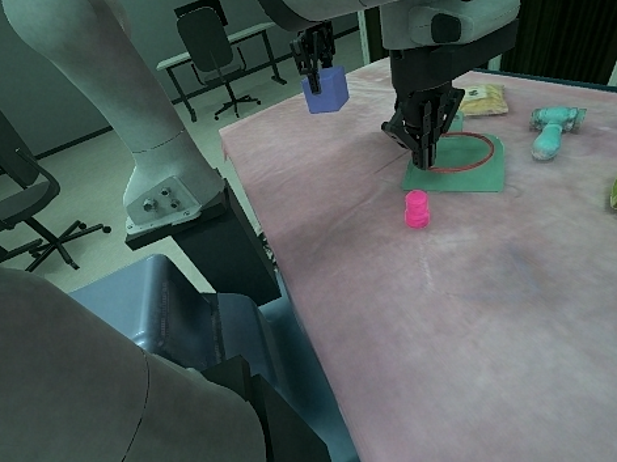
Operator: I'm trying to figure out if the blue cube at [333, 102] or the small pink cylinder at [415, 217] is closer to the camera. Which?
A) the small pink cylinder B) the blue cube
Robot: A
Operator: Order point [46, 17] and point [199, 305] by distance to the camera: which is closest?
A) point [199, 305] B) point [46, 17]
Robot: B
Operator: So how far away from us is the turquoise toy hammer at [550, 117] in this picture?
A) 14.0 cm B) 20.9 cm C) 31.1 cm D) 46.3 cm
Robot: D
Operator: Let me know the depth of point [127, 391].
A) 48.0 cm B) 26.5 cm C) 14.6 cm
Robot: C
Operator: what is distance between the small pink cylinder at [415, 217] and the turquoise toy hammer at [550, 117]
A) 91.8 cm B) 44.2 cm C) 63.7 cm D) 30.7 cm
Robot: D
